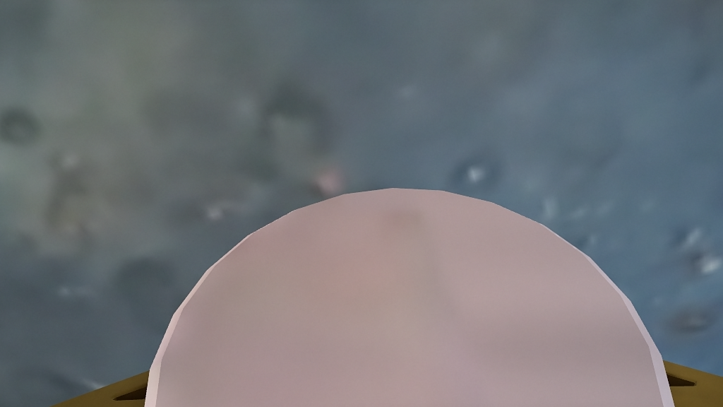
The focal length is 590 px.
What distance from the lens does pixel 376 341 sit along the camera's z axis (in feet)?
0.226

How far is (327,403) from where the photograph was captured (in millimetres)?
64

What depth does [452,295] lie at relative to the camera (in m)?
0.073

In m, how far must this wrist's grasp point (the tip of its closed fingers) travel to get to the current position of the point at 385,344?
0.030

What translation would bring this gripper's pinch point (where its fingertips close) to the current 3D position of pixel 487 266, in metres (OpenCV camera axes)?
(0.010, -0.020, -0.020)

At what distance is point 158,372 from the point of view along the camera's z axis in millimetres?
68

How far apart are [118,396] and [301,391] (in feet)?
0.105

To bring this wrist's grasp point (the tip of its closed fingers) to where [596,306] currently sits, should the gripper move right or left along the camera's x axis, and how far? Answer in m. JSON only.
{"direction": "right", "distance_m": 0.022}

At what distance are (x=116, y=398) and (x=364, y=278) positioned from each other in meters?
0.039

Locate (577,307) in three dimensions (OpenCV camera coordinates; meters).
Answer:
(0.026, 0.012, 0.071)

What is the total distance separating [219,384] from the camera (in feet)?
0.216

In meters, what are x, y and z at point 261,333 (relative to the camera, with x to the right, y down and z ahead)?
(-0.012, 0.016, 0.070)

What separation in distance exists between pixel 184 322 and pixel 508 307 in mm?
40

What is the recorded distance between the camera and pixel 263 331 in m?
0.071

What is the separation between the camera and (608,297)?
0.072 m

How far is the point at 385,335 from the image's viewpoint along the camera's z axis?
2.73 inches

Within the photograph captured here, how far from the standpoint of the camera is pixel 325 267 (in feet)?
0.254

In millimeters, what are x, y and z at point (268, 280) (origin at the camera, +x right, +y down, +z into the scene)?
(-12, 10, 76)

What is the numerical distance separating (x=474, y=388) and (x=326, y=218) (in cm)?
3.2

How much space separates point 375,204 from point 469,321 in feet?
0.076
